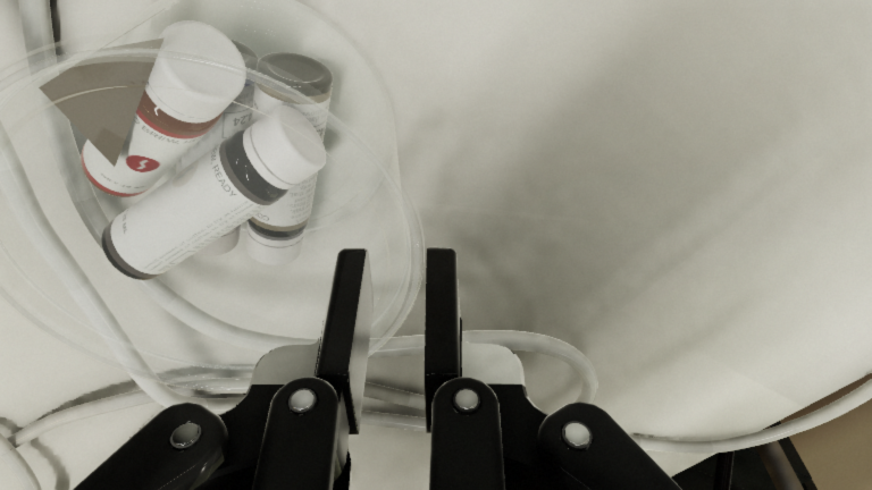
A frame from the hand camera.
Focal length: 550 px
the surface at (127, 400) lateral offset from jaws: 6in left
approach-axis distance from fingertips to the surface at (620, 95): 3in
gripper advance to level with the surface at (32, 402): 3in
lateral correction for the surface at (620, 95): Right
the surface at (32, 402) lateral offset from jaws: 9in left
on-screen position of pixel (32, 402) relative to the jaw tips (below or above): Below
